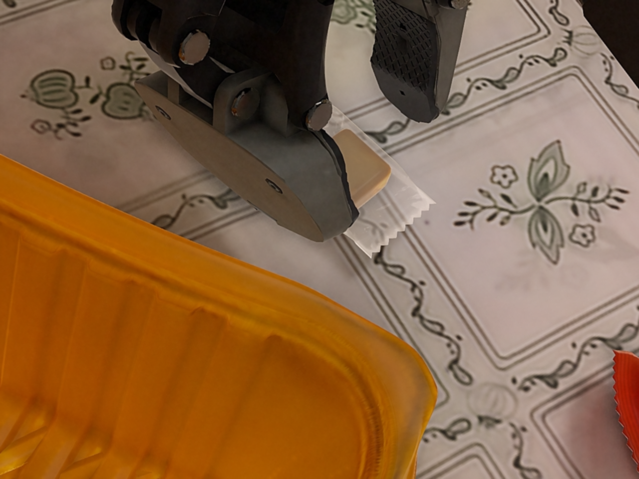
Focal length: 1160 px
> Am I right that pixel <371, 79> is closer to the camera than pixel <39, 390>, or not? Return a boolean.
false
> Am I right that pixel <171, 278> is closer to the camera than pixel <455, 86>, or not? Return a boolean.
true
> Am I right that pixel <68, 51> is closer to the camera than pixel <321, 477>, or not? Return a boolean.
false
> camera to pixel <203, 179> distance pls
32.5 centimeters
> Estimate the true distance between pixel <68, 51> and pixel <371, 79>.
9.1 centimeters
